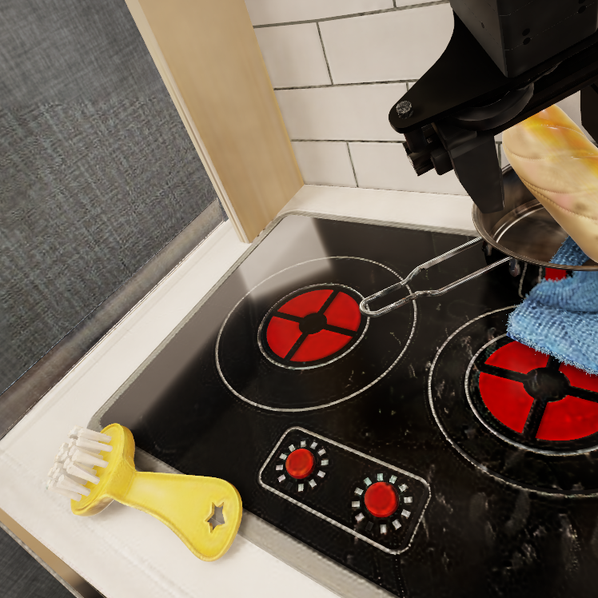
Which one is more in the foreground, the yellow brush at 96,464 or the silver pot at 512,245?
The yellow brush.
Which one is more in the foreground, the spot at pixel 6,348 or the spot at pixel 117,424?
The spot at pixel 117,424.
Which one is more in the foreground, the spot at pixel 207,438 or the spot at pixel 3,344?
The spot at pixel 207,438.
